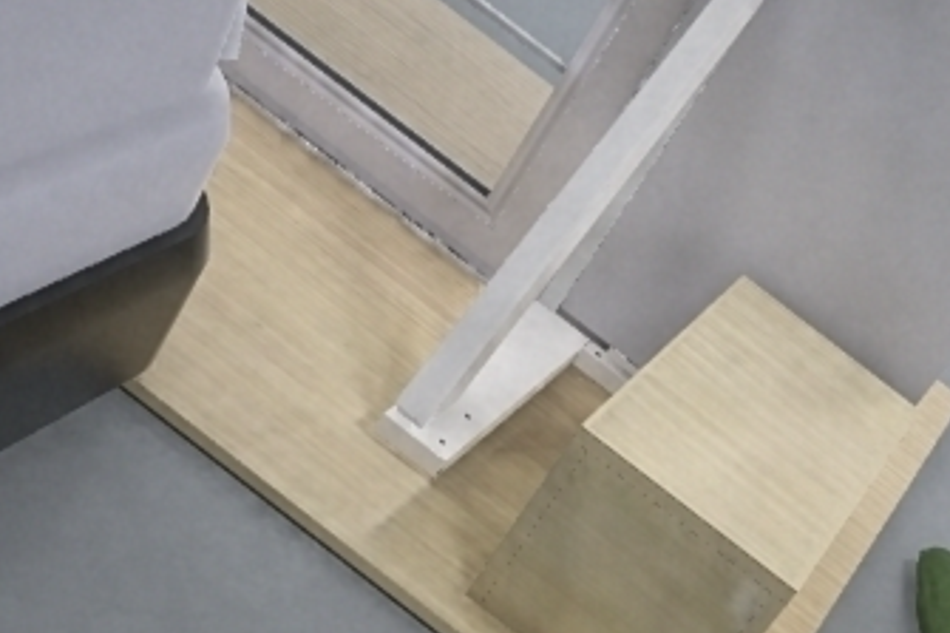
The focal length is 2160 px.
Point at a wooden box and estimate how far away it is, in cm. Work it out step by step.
Pixel: (733, 407)
Edges: (585, 420), (802, 587)
Size in the image = √((802 − 585)² + (587 − 420)²) = 274 px
Real size ≈ 25.1 cm
Distance from the camera = focal length × real size ÷ size in the image = 2160 × 25.1 ÷ 274 = 197.9 cm
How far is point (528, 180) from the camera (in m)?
2.501
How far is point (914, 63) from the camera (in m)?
2.305
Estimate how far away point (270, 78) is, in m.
2.555
